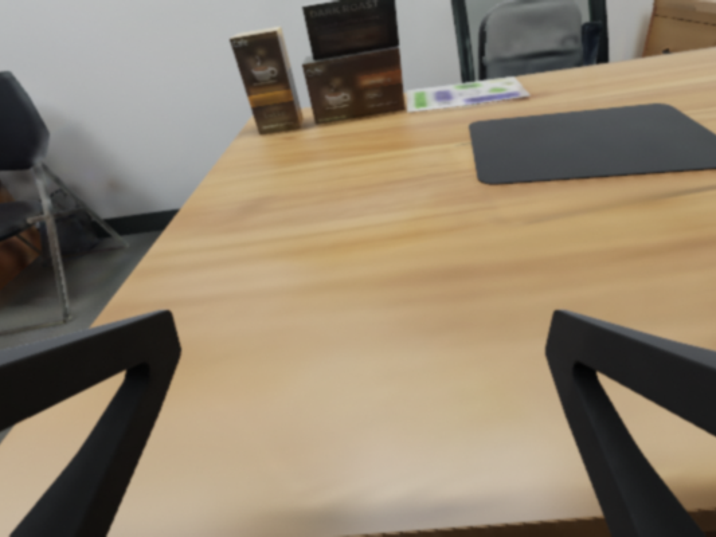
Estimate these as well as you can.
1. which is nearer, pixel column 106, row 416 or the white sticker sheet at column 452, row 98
pixel column 106, row 416
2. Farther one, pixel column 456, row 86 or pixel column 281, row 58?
pixel column 456, row 86
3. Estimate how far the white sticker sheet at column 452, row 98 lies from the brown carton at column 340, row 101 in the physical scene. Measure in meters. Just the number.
0.190
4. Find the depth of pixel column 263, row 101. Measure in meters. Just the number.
0.666
